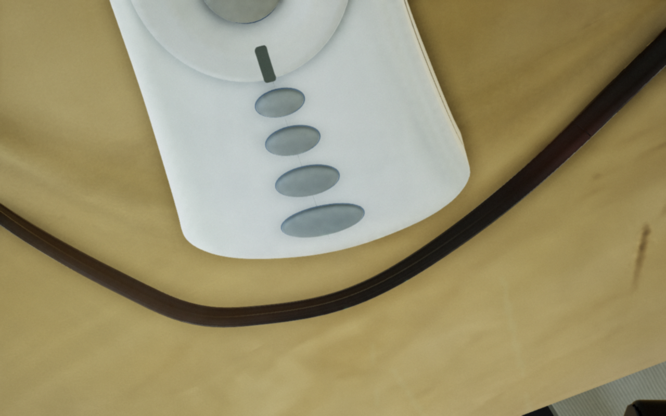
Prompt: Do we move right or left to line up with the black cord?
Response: Looks like right.

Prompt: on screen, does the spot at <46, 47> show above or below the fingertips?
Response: In the 2D image, the spot at <46, 47> is above the fingertips.

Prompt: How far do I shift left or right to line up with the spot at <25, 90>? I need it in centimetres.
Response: Maybe 6.4 cm to the left.

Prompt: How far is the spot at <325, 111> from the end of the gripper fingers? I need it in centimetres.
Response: Something like 4.8 cm.

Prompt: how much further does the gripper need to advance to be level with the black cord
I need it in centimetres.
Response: 6.0 cm in the pointing direction.

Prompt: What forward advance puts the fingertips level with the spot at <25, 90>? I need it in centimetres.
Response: I'd say 7.5 cm.

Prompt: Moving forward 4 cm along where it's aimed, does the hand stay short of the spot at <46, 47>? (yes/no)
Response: yes

